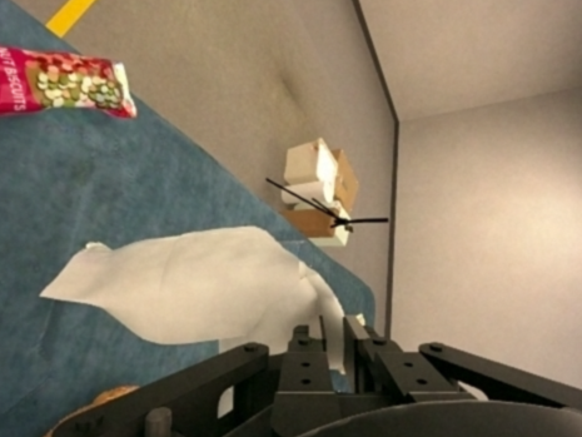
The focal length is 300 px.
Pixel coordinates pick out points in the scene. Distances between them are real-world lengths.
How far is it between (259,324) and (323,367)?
0.079 metres

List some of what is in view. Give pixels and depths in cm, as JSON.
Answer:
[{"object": "pink snack bag", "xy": [24, 83], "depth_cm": 28.5}]

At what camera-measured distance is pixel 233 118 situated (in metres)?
1.695

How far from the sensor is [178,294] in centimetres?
14.4

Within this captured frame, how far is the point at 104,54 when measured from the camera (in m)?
1.112

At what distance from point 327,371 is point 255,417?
1.9 cm

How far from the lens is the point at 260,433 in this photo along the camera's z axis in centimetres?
6.3

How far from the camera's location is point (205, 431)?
82 mm

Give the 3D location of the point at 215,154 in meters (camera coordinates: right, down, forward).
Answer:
(-0.385, -0.340, 1.572)

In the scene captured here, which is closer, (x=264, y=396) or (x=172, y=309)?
(x=264, y=396)

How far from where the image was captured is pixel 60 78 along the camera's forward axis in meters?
0.306

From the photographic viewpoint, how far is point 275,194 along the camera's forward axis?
2027 millimetres

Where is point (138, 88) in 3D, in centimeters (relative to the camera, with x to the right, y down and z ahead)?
(-61.4, -53.3, 122.1)

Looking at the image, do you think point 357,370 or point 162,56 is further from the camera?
point 162,56

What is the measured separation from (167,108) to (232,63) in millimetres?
589

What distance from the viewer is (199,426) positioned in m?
0.081

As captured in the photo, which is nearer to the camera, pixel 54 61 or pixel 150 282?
pixel 150 282

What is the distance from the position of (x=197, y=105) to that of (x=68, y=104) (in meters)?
1.263
